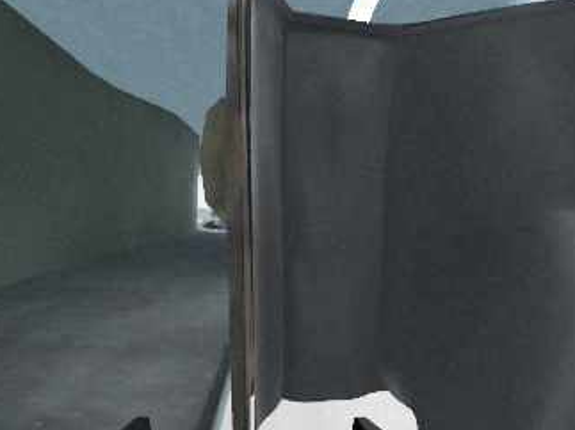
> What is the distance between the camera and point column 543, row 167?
Around 7.3 inches
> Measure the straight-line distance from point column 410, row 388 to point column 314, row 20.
Around 7.1 inches
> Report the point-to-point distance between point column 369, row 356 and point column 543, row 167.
Around 4.8 inches
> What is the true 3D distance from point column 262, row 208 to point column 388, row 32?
Around 4.8 inches
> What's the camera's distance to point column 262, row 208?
Around 8.3 inches
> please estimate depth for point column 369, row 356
Around 8.9 inches
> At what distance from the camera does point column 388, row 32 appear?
Around 9.5 inches
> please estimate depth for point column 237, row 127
Around 4.6 inches
